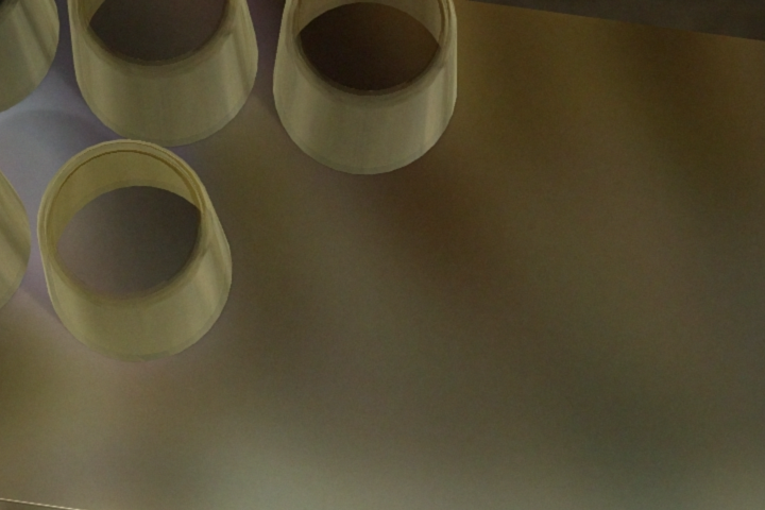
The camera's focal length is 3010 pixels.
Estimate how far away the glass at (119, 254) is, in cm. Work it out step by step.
True size ≈ 6.3 cm
Edge pixels: (46, 282), (217, 218)
Size in pixels = √((217 − 46)² + (282 − 218)²) = 183 px
Depth = focal length × true size / size in pixels = 3010 × 6.3 / 183 = 103.6 cm
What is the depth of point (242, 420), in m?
1.06
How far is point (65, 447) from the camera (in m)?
1.06
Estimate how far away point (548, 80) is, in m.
1.08
